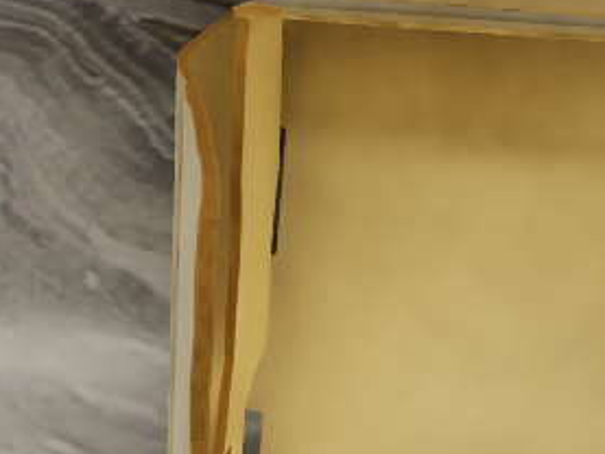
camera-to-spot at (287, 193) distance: 144 mm
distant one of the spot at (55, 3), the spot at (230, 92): the spot at (55, 3)
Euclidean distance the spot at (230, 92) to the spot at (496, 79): 37 mm
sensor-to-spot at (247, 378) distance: 122 mm
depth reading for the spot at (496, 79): 135 mm
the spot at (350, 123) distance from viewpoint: 139 mm
